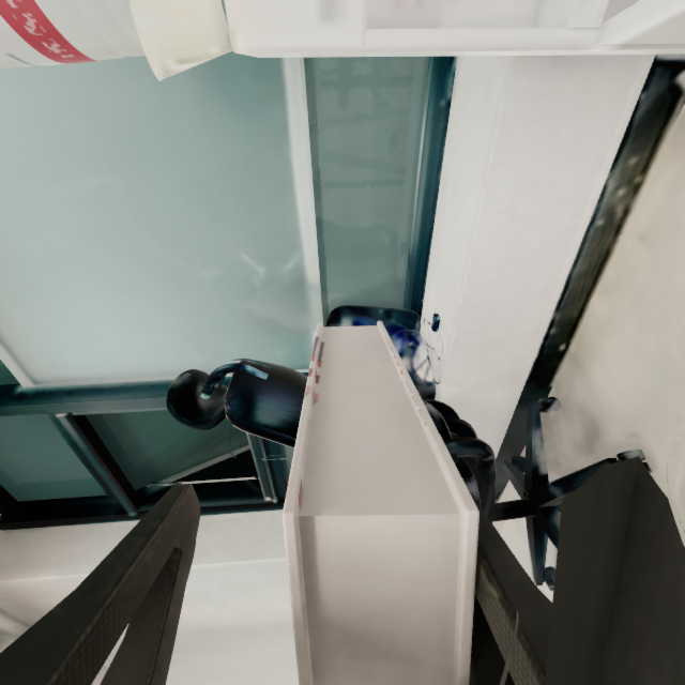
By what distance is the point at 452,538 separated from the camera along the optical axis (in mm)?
81

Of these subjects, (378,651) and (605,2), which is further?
(605,2)

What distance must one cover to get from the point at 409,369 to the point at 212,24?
3.386ft

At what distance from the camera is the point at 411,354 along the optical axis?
4.352ft

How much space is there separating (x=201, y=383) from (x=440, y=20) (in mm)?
956

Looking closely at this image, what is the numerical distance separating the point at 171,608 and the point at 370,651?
5.0 cm

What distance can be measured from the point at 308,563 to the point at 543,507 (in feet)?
4.190

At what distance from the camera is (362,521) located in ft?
0.265

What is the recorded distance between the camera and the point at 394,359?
0.551ft

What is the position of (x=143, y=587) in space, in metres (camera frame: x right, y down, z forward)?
(-0.043, 0.052, 0.082)

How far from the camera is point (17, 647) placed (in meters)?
0.063

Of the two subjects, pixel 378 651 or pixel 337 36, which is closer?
pixel 378 651

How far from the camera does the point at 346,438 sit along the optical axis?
0.110 meters

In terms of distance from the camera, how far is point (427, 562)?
0.083m

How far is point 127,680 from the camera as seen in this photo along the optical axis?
3.40 inches

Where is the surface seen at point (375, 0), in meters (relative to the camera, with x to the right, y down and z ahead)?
(0.044, -0.462, 0.517)

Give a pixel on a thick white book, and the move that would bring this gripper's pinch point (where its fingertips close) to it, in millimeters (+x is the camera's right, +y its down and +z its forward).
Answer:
[410, 500], offset (22, -9, -26)

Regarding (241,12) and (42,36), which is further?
(42,36)
